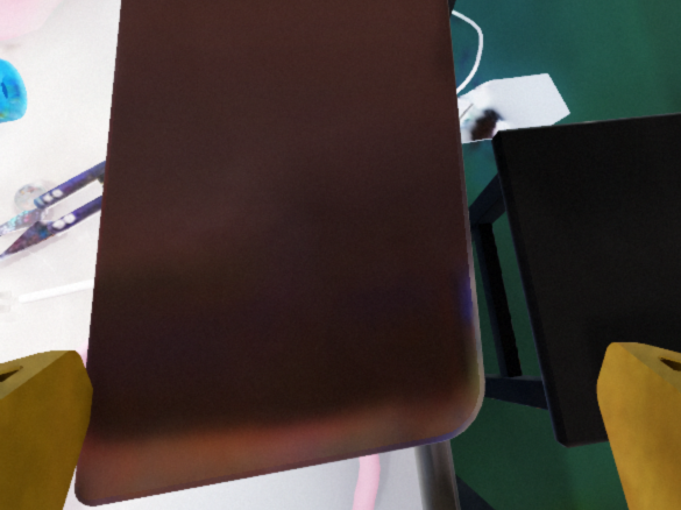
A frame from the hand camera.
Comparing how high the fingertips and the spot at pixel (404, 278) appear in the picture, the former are lower.
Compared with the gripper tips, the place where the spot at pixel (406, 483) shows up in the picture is lower.
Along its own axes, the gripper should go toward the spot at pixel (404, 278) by 1.2 centimeters right and 0.8 centimeters up.
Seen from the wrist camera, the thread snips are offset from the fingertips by 14.4 centimeters left.
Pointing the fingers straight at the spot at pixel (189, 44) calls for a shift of 3.6 centimeters left and 4.7 centimeters up.
